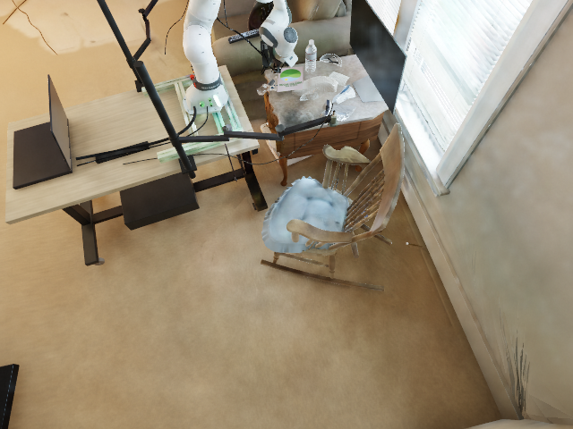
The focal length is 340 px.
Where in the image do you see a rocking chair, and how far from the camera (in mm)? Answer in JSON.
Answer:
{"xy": [391, 175], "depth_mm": 1380}

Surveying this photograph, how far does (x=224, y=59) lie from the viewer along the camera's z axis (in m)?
2.04

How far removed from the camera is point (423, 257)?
6.811ft

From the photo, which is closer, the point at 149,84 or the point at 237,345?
the point at 149,84

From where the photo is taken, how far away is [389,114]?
232.5 centimetres

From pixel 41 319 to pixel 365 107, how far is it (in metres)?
2.22

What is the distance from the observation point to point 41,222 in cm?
228.7

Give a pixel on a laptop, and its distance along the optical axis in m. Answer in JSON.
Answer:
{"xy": [37, 149], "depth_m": 1.650}

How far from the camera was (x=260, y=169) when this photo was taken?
243.9 centimetres

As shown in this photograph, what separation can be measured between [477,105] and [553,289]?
2.417 ft

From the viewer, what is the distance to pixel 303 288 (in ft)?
6.60

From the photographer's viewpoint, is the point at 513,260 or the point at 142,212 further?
the point at 142,212

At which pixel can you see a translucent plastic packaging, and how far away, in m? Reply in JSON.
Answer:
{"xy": [315, 81], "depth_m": 1.988}

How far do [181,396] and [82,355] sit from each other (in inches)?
23.92

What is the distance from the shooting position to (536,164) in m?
1.15

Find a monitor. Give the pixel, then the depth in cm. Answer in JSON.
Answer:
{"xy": [371, 31], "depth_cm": 172.2}

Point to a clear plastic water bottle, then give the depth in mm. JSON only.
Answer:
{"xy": [310, 59], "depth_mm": 2008}

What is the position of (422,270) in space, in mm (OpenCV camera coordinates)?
(808, 333, 2039)

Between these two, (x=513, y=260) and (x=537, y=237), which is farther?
(x=513, y=260)

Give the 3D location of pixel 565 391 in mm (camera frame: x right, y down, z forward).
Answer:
(997, 632, 1223)

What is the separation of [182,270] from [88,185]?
756mm

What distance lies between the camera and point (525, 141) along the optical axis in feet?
3.86
